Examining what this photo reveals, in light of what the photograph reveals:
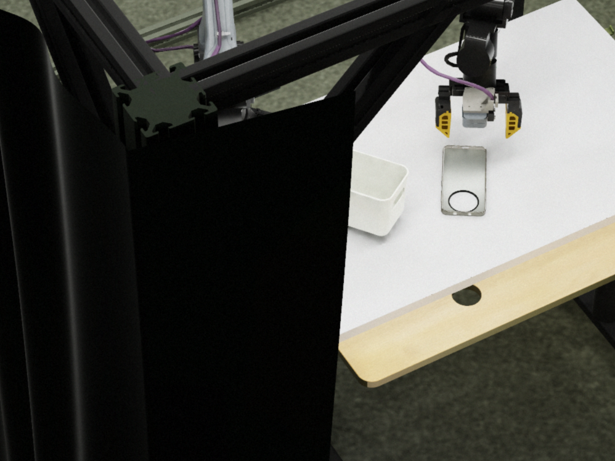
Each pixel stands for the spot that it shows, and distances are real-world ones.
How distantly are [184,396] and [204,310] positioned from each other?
134 mm

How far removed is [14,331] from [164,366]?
42.9cm

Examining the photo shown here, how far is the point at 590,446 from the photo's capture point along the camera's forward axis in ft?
15.92

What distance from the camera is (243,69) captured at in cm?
258.9

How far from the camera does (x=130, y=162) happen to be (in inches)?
98.82

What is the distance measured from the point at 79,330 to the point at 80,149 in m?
0.31

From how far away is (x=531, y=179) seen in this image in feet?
14.65

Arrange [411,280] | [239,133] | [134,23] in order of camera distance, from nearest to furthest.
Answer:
[239,133], [411,280], [134,23]

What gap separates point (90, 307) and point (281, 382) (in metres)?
0.23

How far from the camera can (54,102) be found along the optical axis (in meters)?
2.63

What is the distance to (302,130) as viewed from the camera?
2.56 meters

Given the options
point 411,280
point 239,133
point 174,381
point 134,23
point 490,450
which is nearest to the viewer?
point 239,133

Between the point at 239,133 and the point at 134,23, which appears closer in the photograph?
the point at 239,133

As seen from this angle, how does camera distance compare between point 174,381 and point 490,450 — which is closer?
point 174,381

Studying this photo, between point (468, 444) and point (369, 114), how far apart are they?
2.21 m

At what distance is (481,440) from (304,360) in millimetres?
2088

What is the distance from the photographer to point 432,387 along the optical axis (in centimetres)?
495.5

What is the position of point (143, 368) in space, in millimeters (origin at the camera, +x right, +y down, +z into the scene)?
(-175, 148, 2744)

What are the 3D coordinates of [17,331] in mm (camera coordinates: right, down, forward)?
(-352, 123, 3121)

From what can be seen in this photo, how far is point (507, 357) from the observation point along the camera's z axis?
5004 mm

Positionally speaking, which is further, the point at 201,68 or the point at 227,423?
the point at 227,423

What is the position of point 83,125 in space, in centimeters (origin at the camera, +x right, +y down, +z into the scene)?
(-22.4, -10.5, 256.4)

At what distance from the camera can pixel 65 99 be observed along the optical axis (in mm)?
2573
